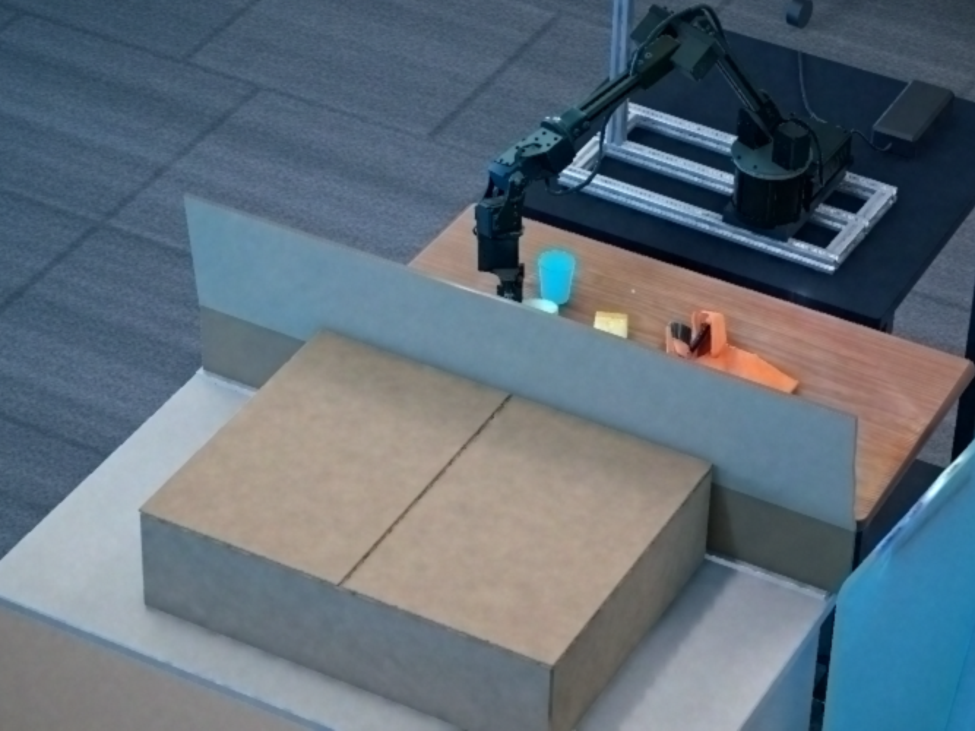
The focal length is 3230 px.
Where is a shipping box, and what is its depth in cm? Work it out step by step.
Location: (344, 541)
Edges: (190, 458), (656, 619)
Apparent size = √((656 − 190)² + (619 − 458)²) = 493 px
Real size ≈ 53.5 cm
Depth = focal length × real size ÷ apparent size = 3230 × 53.5 ÷ 493 = 350.5 cm
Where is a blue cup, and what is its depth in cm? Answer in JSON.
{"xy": [554, 268], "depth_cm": 382.3}
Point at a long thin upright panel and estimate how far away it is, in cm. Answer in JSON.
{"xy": [788, 475], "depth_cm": 349.4}
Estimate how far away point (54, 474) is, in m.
4.754
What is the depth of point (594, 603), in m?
3.344
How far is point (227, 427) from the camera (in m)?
3.564
